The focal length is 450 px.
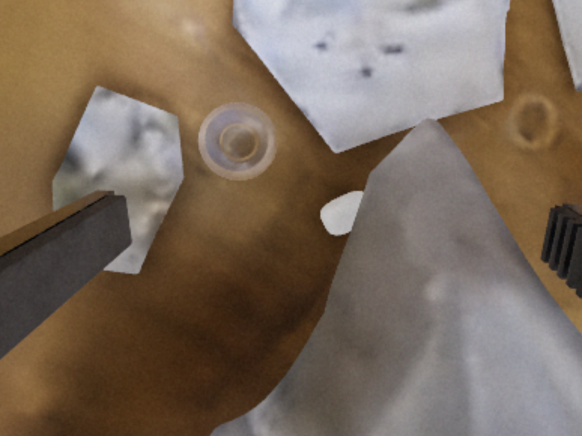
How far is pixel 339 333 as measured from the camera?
0.121 m

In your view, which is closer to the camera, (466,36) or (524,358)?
(524,358)

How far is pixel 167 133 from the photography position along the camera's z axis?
0.506 feet

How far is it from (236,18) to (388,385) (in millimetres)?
124

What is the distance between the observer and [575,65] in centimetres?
17.3

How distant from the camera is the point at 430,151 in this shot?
12.8 centimetres

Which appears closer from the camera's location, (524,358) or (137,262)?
(524,358)

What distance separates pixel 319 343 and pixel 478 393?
43mm

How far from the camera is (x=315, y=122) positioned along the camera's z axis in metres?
0.157

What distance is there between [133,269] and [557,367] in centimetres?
13.2

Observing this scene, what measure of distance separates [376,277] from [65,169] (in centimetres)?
10.6

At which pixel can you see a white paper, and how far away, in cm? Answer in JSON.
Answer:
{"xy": [345, 11], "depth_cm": 15.5}

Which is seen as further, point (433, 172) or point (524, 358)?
point (433, 172)

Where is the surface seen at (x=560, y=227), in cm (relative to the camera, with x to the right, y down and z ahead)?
(5.5, 0.2, 8.7)

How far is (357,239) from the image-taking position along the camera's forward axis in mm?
130

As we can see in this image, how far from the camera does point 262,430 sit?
0.380 feet

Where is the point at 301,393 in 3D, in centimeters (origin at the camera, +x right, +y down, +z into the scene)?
(0.3, 4.4, 11.4)

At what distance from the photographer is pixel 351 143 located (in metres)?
0.158
